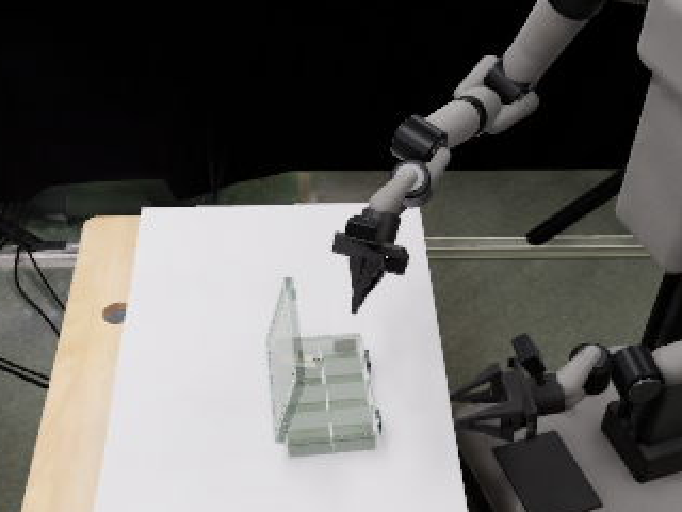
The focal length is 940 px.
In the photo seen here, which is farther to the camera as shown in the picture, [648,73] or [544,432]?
[648,73]

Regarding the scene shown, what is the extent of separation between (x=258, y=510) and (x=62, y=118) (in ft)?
5.275

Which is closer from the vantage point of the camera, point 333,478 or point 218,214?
point 333,478

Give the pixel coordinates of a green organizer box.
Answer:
(346, 421)

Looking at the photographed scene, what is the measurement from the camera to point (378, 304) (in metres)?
1.532

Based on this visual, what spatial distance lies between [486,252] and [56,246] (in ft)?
3.906

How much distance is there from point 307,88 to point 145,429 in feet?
4.814

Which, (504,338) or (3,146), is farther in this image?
(3,146)

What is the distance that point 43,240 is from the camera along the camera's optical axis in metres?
2.705

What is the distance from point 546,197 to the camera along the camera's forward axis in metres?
2.882

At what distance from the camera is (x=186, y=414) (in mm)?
1356

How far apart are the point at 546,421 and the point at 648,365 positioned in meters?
0.763

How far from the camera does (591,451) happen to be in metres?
1.923

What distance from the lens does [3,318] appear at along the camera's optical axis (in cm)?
246.5

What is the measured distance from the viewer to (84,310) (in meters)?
1.546

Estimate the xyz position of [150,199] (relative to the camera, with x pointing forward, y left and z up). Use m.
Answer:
(2.850, 0.571, 0.166)

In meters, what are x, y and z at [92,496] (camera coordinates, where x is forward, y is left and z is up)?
(1.275, 0.341, -0.329)

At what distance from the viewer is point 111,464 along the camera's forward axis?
1.290 meters
